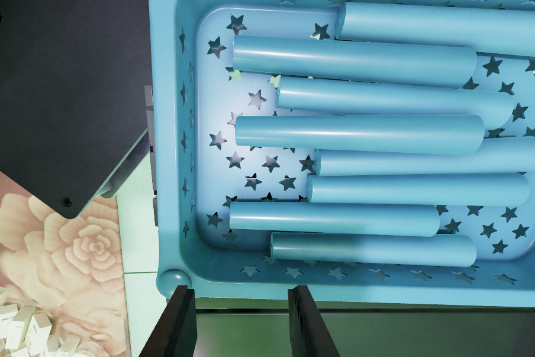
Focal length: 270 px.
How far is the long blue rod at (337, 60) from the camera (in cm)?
14.4
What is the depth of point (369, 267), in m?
0.180
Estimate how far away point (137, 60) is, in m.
0.278
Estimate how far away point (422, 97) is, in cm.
14.9
